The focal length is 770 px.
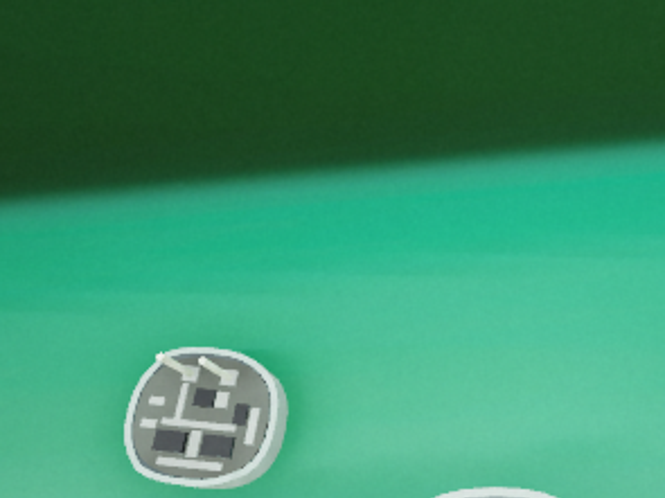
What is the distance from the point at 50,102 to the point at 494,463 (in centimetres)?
13.5

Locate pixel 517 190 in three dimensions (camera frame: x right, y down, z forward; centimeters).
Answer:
(4.3, -1.4, 17.3)

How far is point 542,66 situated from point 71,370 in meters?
0.126

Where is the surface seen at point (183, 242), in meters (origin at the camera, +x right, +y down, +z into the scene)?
(-0.032, -0.002, 0.183)

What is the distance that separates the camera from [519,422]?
157mm

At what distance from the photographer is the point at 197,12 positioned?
20.4 centimetres

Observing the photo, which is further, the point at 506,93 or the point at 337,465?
the point at 506,93

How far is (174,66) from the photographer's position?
199 mm

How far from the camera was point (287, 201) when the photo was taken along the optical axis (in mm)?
182

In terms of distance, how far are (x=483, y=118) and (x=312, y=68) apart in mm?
45

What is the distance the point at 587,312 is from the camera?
16.2 cm

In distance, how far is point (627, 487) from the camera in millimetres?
149

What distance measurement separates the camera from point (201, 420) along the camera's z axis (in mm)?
158

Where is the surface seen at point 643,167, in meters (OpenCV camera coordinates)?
(0.072, -0.019, 0.170)

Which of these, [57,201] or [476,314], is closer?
[476,314]

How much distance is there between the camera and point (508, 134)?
0.179 meters

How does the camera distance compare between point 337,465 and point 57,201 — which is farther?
point 57,201

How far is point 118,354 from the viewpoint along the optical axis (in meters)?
0.176

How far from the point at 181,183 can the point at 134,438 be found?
0.193 ft

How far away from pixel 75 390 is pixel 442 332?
0.077 metres
